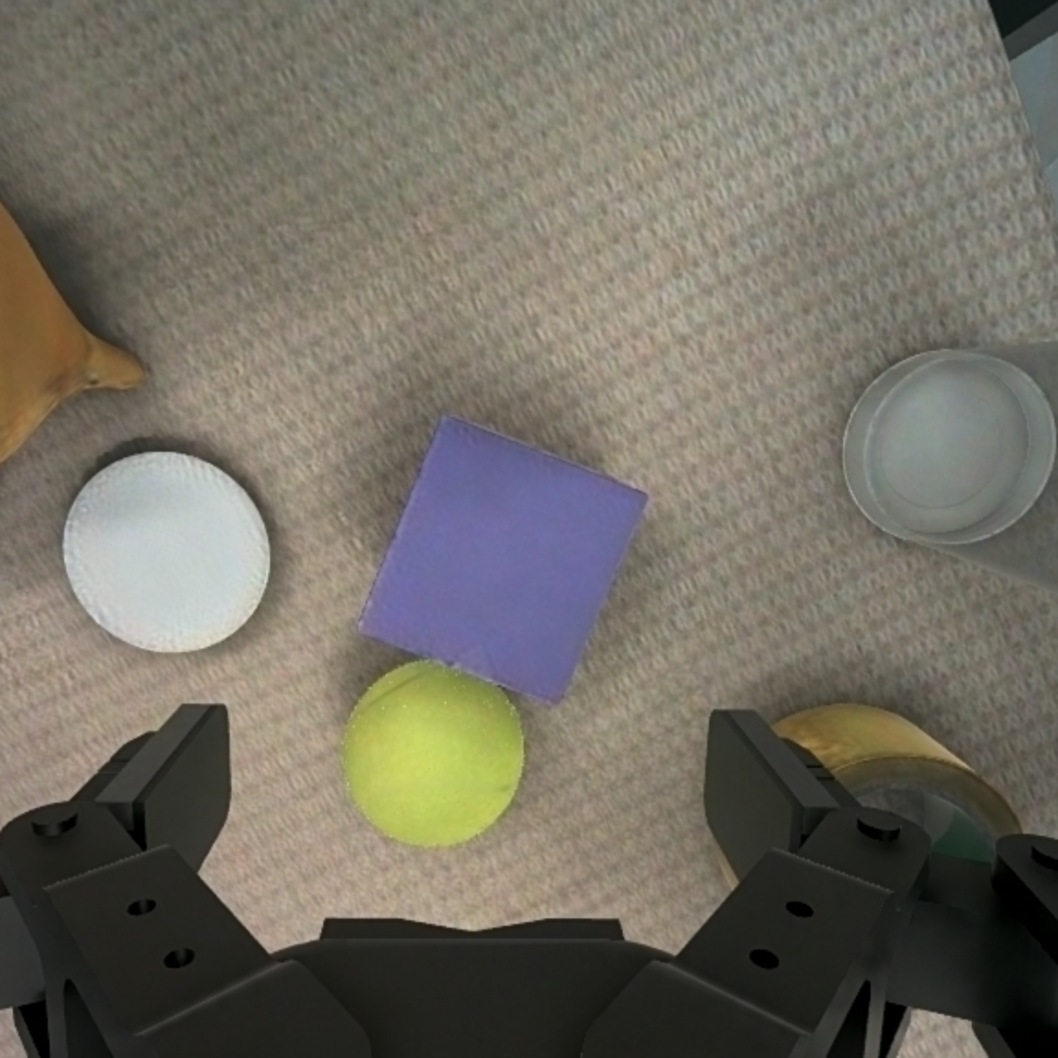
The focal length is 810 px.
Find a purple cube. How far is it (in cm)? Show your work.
Position in the image: (496, 533)
Endpoints: (459, 670), (547, 450)
Span in the image = sqrt((547 - 459)^2 + (670 - 450)^2) = 237 px
Real span: about 7.4 cm
Depth = focal length * real span / span in the image = 810 * 7.4 / 237 = 25.3 cm
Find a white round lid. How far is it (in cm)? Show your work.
Position in the image: (166, 577)
Endpoints: (62, 551), (270, 551)
Span in the image = 270 - 62 = 208 px
Real span: about 7.7 cm
Depth = focal length * real span / span in the image = 810 * 7.7 / 208 = 30.0 cm
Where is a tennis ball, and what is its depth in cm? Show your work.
Position in the image: (430, 774)
Endpoints: (348, 725), (516, 788)
Span in the image = sqrt((516 - 348)^2 + (788 - 725)^2) = 179 px
Real span: about 6.3 cm
Depth = focal length * real span / span in the image = 810 * 6.3 / 179 = 28.5 cm
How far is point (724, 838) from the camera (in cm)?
13.6
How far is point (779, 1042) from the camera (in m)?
0.06
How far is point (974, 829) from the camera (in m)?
0.30
